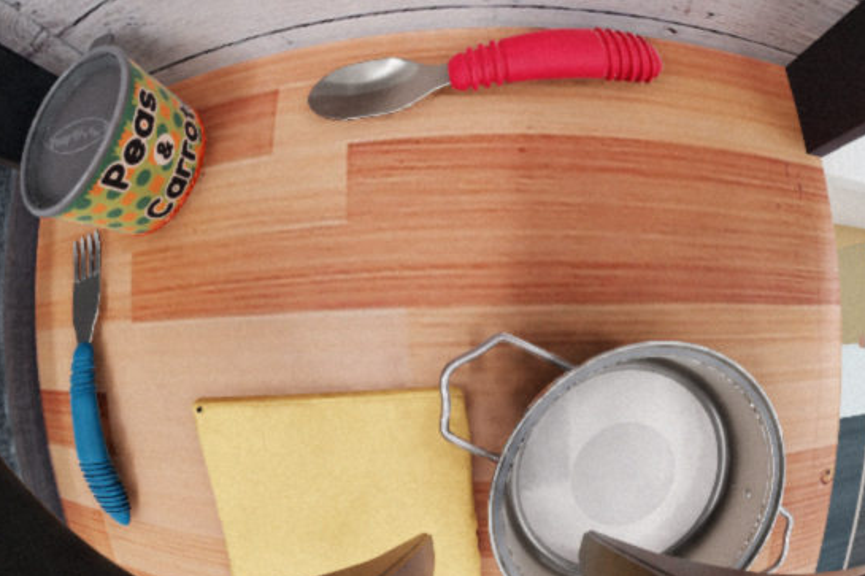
> Please say distance from gripper finger tip until the fork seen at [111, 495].
Estimated at 182 mm.
> What's the fingertip-to-target distance if the target is the silver metal pot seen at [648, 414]?
73 mm in a straight line.
> how to center the jaws on the utensil seen at [365, 81]? left or right, up or down, how much
It needs 53 mm to the left and 123 mm up.
> What do the fingertips have to move, sideways, up/down and forward/back, to reach the surface at [803, 524]?
Move 142 mm to the right, 48 mm down and 27 mm forward.
> How far apart are the fingertips and the surface at [734, 470]?
roughly 98 mm
> Distance from the jaw tips to the utensil seen at [365, 81] along the approach axis?
104 mm in the pointing direction.
